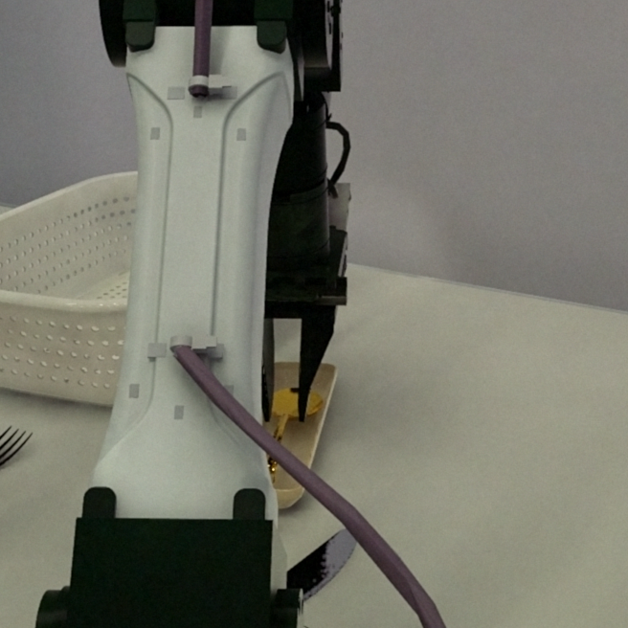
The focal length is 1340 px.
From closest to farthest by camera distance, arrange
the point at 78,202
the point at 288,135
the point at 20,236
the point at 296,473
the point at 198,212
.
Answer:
1. the point at 296,473
2. the point at 198,212
3. the point at 288,135
4. the point at 20,236
5. the point at 78,202

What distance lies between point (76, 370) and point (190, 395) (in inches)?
19.63

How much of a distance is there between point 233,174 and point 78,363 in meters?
0.473

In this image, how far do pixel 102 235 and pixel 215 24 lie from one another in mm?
709

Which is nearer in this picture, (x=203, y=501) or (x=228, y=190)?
(x=203, y=501)

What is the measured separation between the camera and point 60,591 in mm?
459

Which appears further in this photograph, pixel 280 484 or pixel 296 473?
pixel 280 484

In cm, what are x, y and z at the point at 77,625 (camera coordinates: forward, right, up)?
(43.4, -7.6, -10.0)

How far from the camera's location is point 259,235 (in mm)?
503

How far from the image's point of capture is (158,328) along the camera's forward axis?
0.474 metres

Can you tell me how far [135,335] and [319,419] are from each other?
1.480 ft

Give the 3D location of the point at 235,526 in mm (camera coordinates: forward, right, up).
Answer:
(443, -26, -70)

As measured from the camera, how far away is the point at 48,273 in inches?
45.27

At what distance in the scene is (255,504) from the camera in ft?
1.463

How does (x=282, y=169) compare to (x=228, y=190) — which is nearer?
(x=228, y=190)

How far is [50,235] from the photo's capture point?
3.792ft

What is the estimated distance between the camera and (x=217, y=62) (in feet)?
1.680

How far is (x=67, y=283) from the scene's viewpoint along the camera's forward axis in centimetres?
117.3

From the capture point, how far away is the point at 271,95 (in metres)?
0.512

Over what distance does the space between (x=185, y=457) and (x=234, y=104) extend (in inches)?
5.41

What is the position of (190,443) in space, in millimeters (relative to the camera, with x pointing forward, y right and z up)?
(458, -42, -44)

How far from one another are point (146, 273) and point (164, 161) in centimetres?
4.5

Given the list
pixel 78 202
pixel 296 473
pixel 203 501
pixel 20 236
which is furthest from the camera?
pixel 78 202
